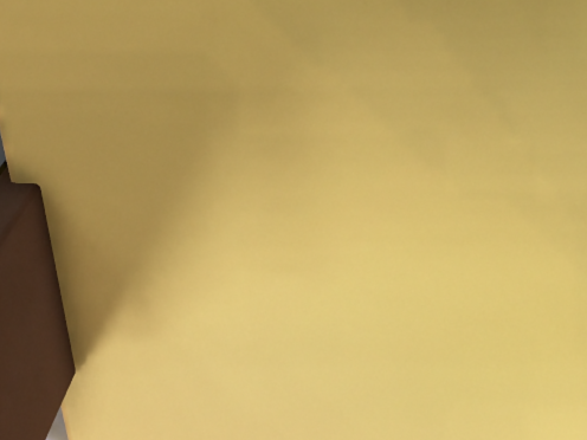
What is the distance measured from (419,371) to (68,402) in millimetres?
26

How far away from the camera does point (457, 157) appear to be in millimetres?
63

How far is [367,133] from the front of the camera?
63 mm

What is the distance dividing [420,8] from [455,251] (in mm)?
16

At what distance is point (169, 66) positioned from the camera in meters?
0.062

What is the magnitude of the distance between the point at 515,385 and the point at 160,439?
26mm

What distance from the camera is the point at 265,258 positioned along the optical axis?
0.221ft

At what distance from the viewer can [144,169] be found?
0.065 metres

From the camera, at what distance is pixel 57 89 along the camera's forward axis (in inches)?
2.50

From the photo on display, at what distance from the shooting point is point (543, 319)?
6.7cm

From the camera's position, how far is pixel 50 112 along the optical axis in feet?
0.211

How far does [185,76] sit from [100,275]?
16 millimetres

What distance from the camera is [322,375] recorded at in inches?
2.81

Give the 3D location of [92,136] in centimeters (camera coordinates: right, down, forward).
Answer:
(-1.3, -0.5, 6.5)

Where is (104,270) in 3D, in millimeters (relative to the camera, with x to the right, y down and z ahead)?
(-13, 3, 69)

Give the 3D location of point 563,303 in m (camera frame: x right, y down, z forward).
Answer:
(0.018, 0.006, 0.067)

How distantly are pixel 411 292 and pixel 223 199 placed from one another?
1.4cm
